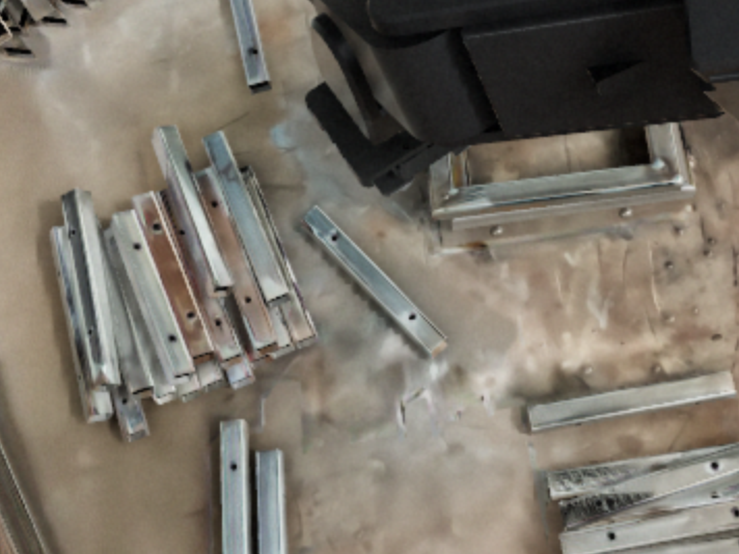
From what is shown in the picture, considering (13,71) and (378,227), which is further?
(13,71)

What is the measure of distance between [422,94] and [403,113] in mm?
23

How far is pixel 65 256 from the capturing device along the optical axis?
88.9cm

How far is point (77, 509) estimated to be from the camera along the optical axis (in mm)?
861

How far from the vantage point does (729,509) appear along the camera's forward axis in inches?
30.65

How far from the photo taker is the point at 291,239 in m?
0.906

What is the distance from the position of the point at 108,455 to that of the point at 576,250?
32.6 centimetres

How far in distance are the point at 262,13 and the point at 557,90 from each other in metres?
0.425

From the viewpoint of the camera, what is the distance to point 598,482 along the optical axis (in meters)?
0.810

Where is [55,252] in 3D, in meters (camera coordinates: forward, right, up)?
(0.895, -0.206, 0.017)

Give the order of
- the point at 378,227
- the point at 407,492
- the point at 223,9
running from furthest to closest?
the point at 223,9 > the point at 378,227 > the point at 407,492

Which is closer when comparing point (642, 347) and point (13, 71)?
point (642, 347)

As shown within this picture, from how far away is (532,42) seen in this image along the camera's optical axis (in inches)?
22.53

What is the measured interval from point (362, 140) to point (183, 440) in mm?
245

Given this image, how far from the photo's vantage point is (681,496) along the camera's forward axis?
2.627ft

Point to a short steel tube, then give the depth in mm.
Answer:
(715, 515), 779 mm

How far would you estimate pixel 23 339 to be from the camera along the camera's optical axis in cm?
90.5

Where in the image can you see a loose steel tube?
(382,293)

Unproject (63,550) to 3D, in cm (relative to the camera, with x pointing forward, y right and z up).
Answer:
(85.3, -18.9, -16.9)
